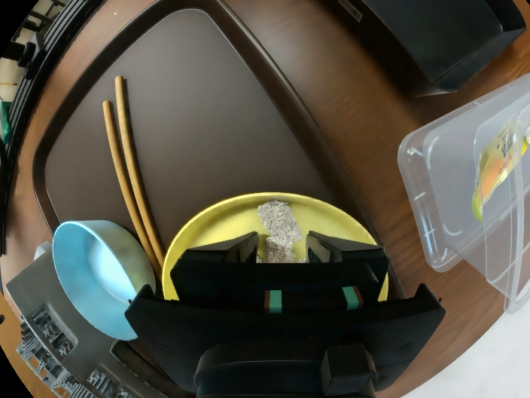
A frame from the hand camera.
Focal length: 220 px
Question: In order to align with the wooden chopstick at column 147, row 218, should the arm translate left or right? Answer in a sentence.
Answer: To bring the tool in line with the wooden chopstick at column 147, row 218, nudge it left.

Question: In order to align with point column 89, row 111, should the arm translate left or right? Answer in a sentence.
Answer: To bring the tool in line with point column 89, row 111, nudge it left.

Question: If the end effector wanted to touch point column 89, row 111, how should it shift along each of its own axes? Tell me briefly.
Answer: It's 186 millimetres left, 112 millimetres up and 27 millimetres forward.

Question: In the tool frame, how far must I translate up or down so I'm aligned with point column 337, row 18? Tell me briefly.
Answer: The gripper should go 175 millimetres up.

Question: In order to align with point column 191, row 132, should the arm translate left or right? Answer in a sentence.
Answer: To bring the tool in line with point column 191, row 132, nudge it left.

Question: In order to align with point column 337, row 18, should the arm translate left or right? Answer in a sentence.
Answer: To bring the tool in line with point column 337, row 18, nudge it right.

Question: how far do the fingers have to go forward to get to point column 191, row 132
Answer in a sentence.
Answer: The forward distance from the fingertips along the gripper's pointing direction to point column 191, row 132 is 22 millimetres.

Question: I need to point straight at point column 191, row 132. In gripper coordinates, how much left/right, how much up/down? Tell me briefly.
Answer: Shift 67 millimetres left and 76 millimetres up.

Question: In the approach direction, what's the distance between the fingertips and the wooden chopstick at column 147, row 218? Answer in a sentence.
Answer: The wooden chopstick at column 147, row 218 lies ahead of the gripper tips, along the gripper axis, by 6 millimetres.

